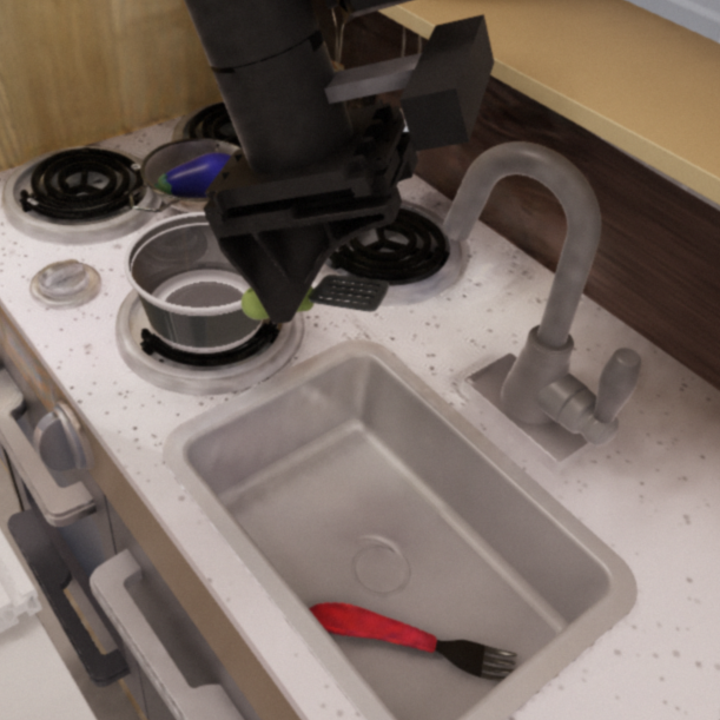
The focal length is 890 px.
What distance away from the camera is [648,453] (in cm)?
61.1

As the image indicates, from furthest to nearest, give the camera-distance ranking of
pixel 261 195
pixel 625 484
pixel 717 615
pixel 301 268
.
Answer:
pixel 625 484 > pixel 717 615 > pixel 301 268 > pixel 261 195

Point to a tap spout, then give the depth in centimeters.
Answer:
[581,240], 50.9 centimeters

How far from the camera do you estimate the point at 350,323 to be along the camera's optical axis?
67.9 cm

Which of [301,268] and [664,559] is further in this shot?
[664,559]

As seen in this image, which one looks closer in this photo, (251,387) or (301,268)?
(301,268)

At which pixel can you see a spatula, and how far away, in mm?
[382,286], 515 mm

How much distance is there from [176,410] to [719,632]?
0.360 m

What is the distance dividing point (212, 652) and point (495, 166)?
0.358 metres

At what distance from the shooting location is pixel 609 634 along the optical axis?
51.3cm

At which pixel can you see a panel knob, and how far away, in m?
[52,427], 0.633 m

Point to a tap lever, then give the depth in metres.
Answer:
[616,376], 0.530 metres

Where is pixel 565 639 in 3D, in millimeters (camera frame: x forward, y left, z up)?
(506, -114, -155)

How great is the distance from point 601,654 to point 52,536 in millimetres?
687

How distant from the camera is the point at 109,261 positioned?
708 mm

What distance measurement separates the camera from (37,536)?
0.997 metres

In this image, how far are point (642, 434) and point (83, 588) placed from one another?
24.57 inches

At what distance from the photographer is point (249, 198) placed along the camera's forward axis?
442 millimetres

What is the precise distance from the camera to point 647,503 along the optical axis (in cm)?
58.1

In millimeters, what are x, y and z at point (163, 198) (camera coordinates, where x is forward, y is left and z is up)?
(730, 163, 134)

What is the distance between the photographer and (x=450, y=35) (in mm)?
427
